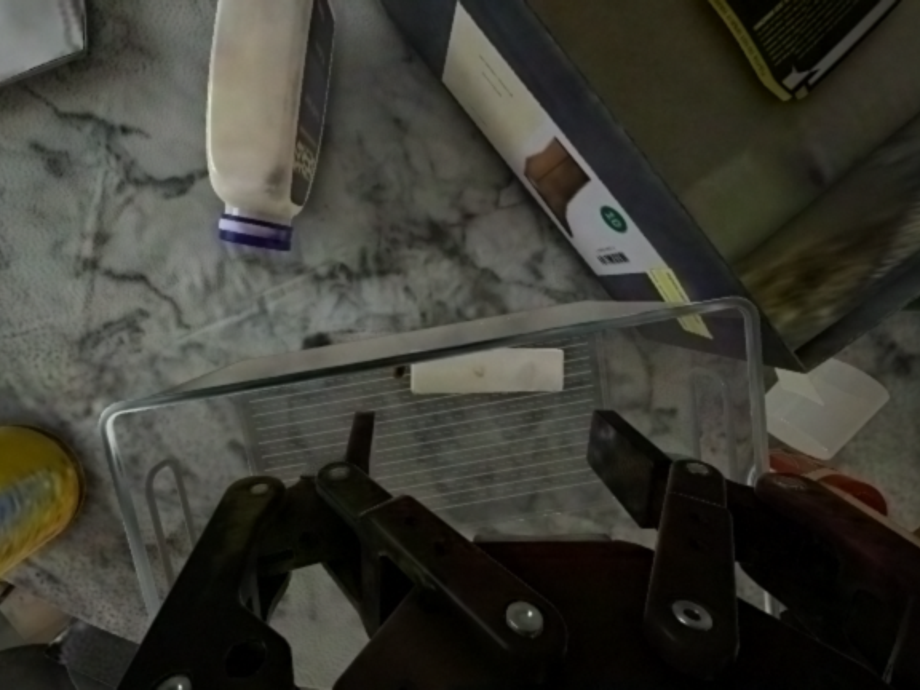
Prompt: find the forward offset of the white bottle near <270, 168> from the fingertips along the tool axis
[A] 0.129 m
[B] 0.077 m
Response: B

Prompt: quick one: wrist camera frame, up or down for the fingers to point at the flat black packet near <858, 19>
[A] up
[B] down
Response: A

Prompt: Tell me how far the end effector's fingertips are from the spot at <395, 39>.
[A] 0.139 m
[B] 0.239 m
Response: B

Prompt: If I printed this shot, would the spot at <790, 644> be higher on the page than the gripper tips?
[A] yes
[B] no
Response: B

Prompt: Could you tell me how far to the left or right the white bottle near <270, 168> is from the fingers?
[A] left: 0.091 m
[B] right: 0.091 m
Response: A

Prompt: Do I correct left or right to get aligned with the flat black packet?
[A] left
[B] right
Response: B

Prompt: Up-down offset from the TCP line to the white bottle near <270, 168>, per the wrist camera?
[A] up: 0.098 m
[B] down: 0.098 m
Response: A

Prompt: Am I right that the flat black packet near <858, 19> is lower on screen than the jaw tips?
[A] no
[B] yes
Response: A

